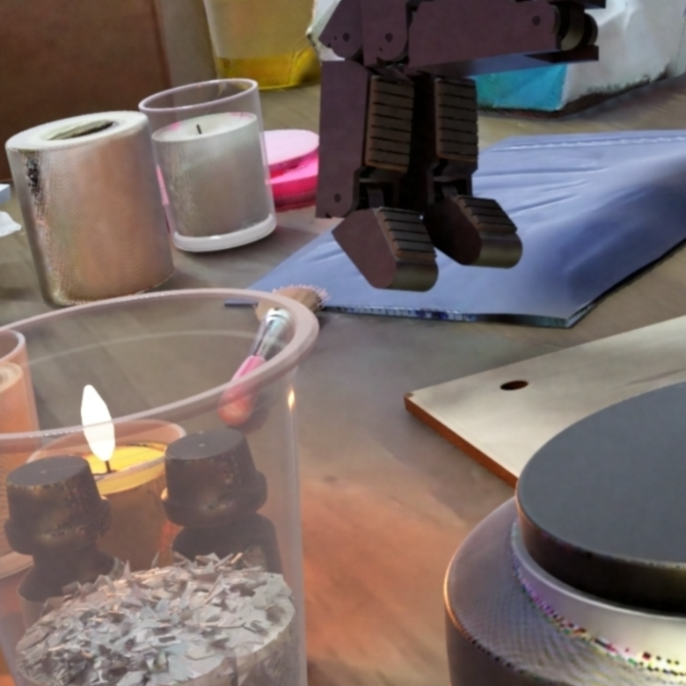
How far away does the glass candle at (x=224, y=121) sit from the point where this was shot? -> 96.9 centimetres
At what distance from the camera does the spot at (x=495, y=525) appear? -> 45.7 centimetres
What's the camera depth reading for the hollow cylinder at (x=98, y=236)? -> 92.9 centimetres
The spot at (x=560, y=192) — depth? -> 93.7 centimetres
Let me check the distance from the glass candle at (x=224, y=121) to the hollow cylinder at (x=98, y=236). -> 8.1 centimetres
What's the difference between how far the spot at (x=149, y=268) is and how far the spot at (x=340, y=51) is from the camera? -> 20.3 centimetres
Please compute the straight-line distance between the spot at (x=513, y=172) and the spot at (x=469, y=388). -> 28.3 centimetres
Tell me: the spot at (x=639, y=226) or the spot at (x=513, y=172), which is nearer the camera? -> The spot at (x=639, y=226)
